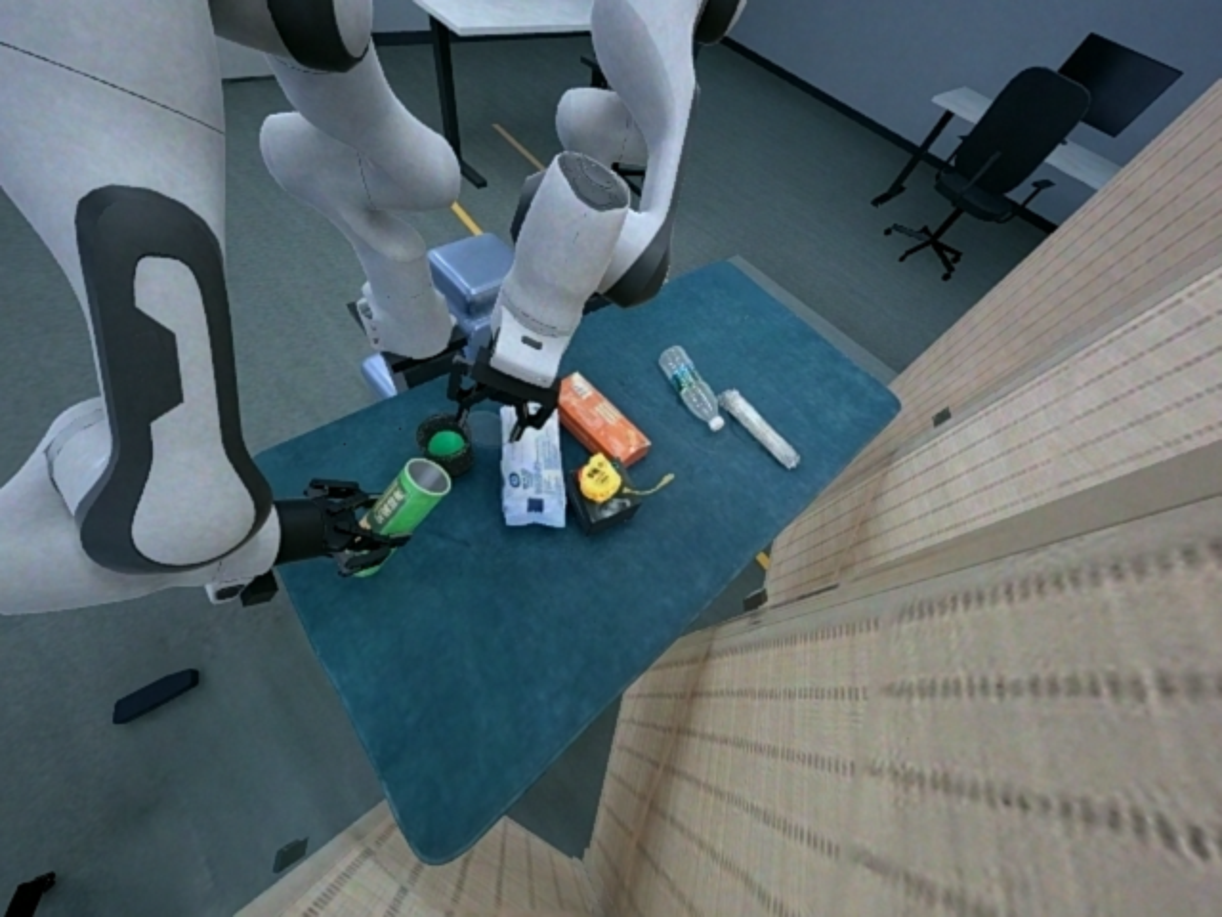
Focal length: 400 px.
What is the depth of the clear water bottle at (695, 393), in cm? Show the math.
True span ≈ 20.0 cm
Edge pixels: (666, 350), (713, 419)
Span in the image = sqrt((713 - 666)^2 + (419 - 350)^2) = 83 px
Depth = focal length * true span / span in the image = 400 * 20.0 / 83 = 96.4 cm
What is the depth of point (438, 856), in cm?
50.5
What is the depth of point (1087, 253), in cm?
88.0
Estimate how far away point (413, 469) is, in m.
0.573
